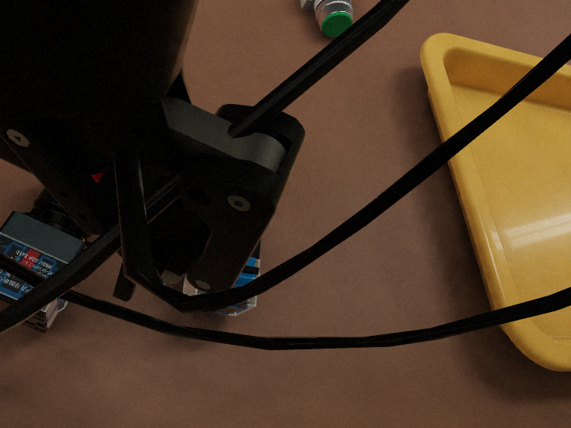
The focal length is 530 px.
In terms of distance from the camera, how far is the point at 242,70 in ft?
1.189

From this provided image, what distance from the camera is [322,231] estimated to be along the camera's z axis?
323mm

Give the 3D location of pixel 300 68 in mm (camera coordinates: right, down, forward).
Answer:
(4, -34, 125)

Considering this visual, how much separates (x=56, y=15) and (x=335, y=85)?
13.06 inches

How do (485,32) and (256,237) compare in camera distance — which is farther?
(485,32)

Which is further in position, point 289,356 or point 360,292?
point 360,292

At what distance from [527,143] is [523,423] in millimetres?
232

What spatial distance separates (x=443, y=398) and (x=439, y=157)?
0.250m

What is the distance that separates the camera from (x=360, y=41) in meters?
0.128

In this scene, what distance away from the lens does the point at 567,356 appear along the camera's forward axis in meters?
0.303

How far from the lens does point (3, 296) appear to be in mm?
210

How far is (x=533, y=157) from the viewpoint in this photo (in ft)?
1.433

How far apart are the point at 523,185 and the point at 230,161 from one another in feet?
1.167

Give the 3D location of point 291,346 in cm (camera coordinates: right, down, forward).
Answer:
(0.1, 3.4, 13.5)

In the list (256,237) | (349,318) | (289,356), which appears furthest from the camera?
(349,318)

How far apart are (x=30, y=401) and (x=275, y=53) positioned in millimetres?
270

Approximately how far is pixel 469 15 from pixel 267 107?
46.2 cm

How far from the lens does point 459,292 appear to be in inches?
13.45

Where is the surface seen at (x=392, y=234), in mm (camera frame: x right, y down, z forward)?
(69, 13, 344)

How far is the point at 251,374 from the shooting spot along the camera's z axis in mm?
264

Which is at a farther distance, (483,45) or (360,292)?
(483,45)

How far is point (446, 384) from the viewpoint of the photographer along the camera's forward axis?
30.5 centimetres

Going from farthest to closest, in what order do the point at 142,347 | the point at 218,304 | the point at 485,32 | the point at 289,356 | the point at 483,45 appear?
the point at 485,32
the point at 483,45
the point at 289,356
the point at 142,347
the point at 218,304
